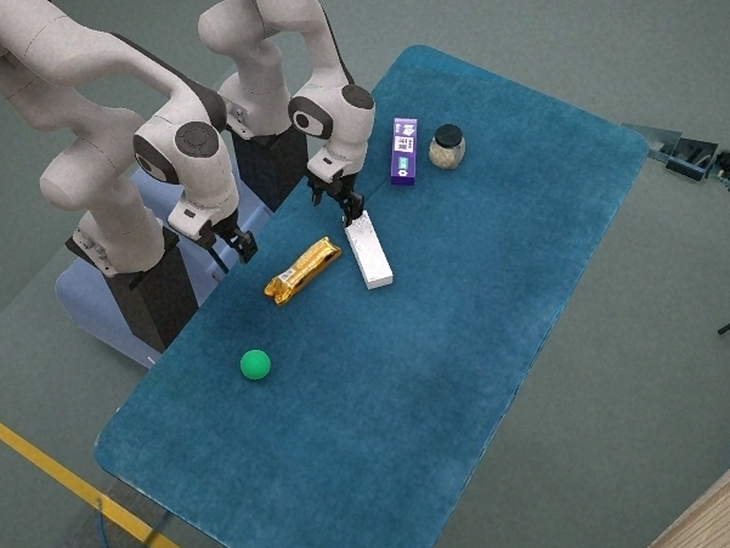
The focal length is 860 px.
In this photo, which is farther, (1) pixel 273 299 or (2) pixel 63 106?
(1) pixel 273 299

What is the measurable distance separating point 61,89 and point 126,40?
0.790 ft

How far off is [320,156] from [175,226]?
43.2 centimetres

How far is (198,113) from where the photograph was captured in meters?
1.455

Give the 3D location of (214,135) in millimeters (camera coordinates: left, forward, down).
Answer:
(243, 1386, -224)

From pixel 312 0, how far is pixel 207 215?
19.37 inches

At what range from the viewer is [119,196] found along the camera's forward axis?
1.785 metres

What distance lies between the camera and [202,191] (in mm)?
1429

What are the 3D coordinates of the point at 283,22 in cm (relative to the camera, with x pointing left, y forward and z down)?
(15.5, 163.8, -48.0)

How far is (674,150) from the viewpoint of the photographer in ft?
10.128

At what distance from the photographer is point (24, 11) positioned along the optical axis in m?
1.401

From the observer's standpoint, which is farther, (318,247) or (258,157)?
(258,157)

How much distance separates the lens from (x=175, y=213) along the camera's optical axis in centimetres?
148.4

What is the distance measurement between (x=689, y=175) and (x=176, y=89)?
7.179ft

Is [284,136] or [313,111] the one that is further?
[284,136]

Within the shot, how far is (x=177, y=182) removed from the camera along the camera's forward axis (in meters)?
1.449

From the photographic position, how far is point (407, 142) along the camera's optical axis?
216.3 cm
